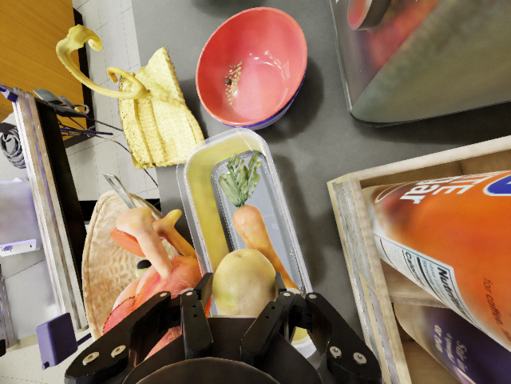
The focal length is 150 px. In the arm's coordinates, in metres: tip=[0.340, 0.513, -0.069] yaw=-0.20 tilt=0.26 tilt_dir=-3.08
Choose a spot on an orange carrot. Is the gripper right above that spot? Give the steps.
Orange carrot: pixel (251, 218)
Going straight down, the gripper lands at: (249, 268)
Offset right in the image ≈ 0.005 m
Offset up in the image ≈ 0.066 m
Image right, in the arm's axes = (cos(yaw), sin(yaw)) = (cos(-0.20), sin(-0.20)) = (0.980, -0.199)
Image up, in the arm's axes = (-sin(yaw), cos(yaw)) = (0.199, 0.980)
Move = offset right · image right + offset up · image up = 0.005 · (0.980, -0.199) + 0.066 · (0.199, 0.980) = (0.018, 0.064) m
New position = tip + move = (0.340, 0.513) + (0.018, 0.064) = (0.358, 0.577) m
Distance to move = √(0.018² + 0.064²) = 0.066 m
Lined up (within 0.02 m)? 0.066 ≥ 0.02, so no
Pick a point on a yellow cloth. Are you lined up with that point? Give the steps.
Yellow cloth: pixel (159, 113)
Going straight down, the gripper lands at: (249, 268)
Offset right in the image ≈ -0.164 m
Offset up in the image ≈ 0.232 m
Image right, in the arm's axes = (cos(yaw), sin(yaw)) = (cos(-0.20), sin(-0.20)) = (0.980, -0.199)
Image up, in the arm's axes = (-sin(yaw), cos(yaw)) = (0.199, 0.980)
Move = offset right · image right + offset up · image up = -0.164 · (0.980, -0.199) + 0.232 · (0.199, 0.980) = (-0.115, 0.260) m
New position = tip + move = (0.340, 0.513) + (-0.115, 0.260) = (0.225, 0.773) m
Distance to move = √((-0.115)² + 0.260²) = 0.284 m
Lined up (within 0.02 m)? 0.284 ≥ 0.02, so no
